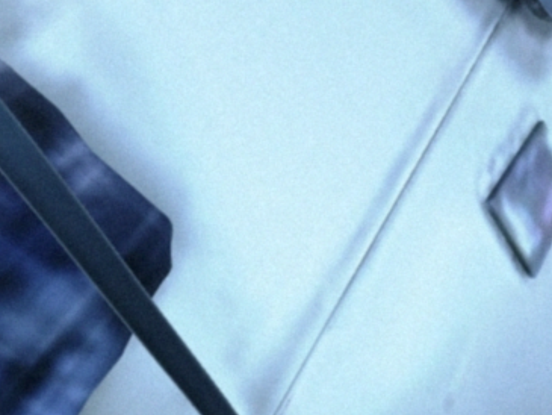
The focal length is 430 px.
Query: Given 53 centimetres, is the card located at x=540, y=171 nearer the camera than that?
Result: yes
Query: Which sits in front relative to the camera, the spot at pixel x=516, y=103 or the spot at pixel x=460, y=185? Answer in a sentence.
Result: Of the spot at pixel x=516, y=103 and the spot at pixel x=460, y=185, the camera is closer to the spot at pixel x=460, y=185.
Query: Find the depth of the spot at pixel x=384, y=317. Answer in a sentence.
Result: The spot at pixel x=384, y=317 appears at a camera distance of 17.8 centimetres.
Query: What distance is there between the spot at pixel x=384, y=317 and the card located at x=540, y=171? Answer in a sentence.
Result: distance from the spot at pixel x=384, y=317 to the card located at x=540, y=171 is roughly 14.8 centimetres
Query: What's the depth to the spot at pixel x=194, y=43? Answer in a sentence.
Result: The photo places the spot at pixel x=194, y=43 at a depth of 14.6 centimetres.
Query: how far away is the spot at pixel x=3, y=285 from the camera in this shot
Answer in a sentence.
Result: As far as I can tell, the spot at pixel x=3, y=285 is 8.1 centimetres from the camera.
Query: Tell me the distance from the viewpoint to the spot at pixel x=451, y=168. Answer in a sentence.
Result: From the lens, the spot at pixel x=451, y=168 is about 21.8 centimetres away.
